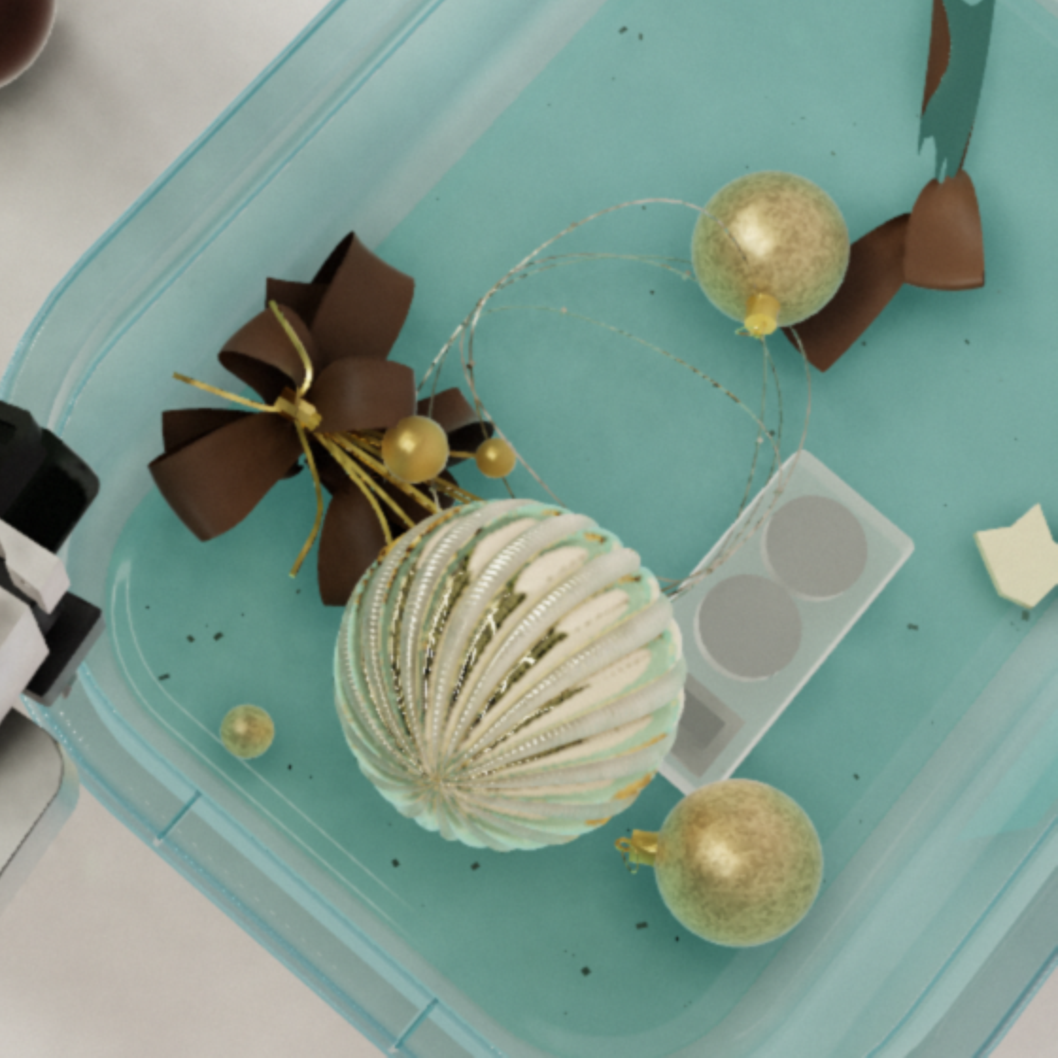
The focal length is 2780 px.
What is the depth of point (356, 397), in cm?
65.1
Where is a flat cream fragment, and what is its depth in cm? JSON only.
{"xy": [1021, 560], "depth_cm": 69.6}
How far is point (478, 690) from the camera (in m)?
0.593
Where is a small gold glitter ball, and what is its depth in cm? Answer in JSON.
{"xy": [735, 883], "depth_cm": 62.9}
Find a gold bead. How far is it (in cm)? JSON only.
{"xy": [237, 732], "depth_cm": 64.6}
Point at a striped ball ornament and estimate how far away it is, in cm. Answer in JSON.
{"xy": [550, 739], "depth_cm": 59.4}
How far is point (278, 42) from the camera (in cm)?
71.2
